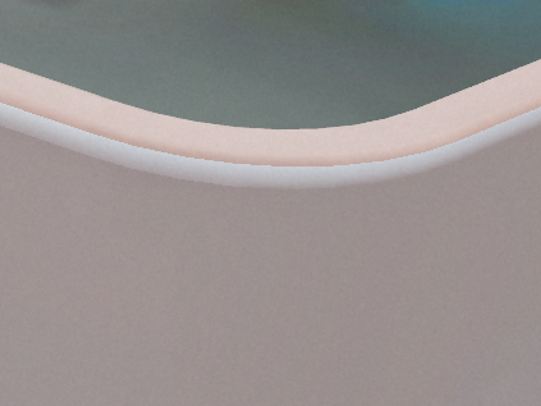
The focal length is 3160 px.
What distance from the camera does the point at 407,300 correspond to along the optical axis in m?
0.78

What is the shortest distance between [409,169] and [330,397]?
0.07 meters

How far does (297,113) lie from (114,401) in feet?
0.61

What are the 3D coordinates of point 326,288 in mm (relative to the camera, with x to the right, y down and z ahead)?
(14, 21, 762)

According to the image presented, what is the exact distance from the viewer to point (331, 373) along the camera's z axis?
78.0 cm

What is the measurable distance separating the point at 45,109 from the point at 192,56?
229 mm

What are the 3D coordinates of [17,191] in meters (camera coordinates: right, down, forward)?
(-0.061, -0.003, 0.758)

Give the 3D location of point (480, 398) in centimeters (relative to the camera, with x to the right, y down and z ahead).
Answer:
(5.6, 5.2, 84.2)

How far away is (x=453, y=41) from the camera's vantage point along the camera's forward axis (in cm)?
100.0

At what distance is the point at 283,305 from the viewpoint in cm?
76.0

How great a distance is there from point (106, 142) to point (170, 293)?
44 mm

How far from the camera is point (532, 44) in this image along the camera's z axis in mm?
1005

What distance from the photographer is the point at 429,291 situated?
2.586 feet

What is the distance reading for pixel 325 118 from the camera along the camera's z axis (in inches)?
37.08

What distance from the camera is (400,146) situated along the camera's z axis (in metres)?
0.75

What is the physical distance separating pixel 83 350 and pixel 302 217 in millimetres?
69

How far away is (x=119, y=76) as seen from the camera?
95.0cm
